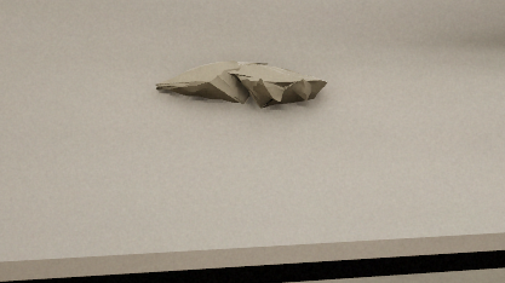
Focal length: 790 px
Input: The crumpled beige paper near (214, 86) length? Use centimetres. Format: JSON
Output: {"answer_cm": 5.9}
